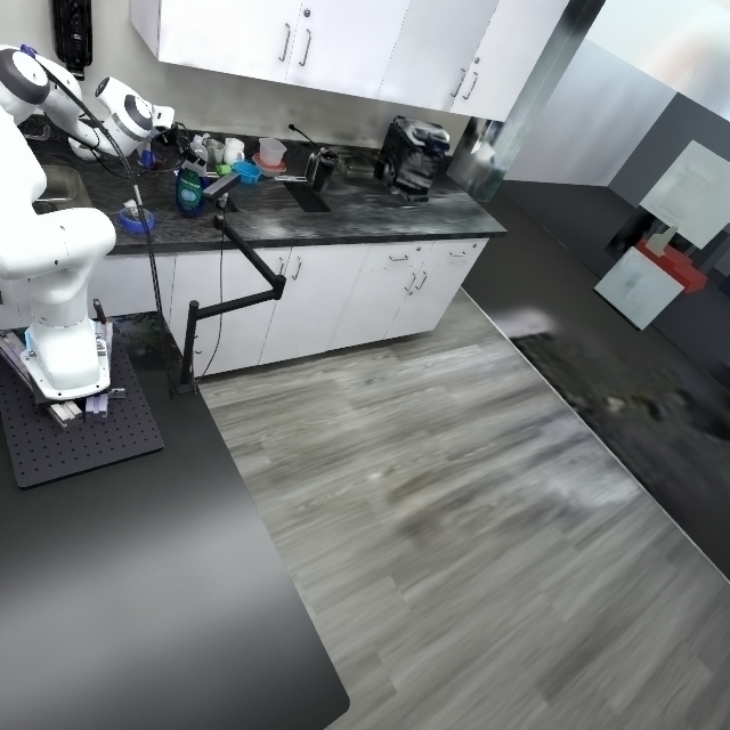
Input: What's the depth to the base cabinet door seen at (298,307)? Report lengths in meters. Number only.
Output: 2.25
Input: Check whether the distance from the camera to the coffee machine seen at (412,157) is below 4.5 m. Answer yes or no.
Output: yes
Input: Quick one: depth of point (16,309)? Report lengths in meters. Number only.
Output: 1.54
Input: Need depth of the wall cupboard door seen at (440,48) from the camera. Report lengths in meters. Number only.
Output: 1.94
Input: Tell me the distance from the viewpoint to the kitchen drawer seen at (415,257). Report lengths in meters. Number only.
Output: 2.45
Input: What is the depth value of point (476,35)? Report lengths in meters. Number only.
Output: 1.99
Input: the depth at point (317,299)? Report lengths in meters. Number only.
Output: 2.28
